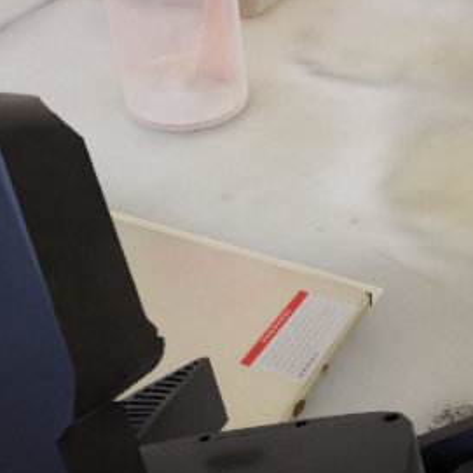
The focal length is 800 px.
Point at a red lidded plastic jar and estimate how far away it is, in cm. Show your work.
Position in the image: (175, 37)
Edge pixels: (112, 30), (238, 16)
Apparent span = sqrt((238 - 112)^2 + (30 - 16)^2) = 127 px
Physical span ≈ 9.5 cm
Depth = focal length * physical span / apparent span = 800 * 9.5 / 127 = 59.8 cm
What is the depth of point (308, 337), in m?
0.45
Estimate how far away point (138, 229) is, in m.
0.52
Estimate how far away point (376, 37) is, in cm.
75.1
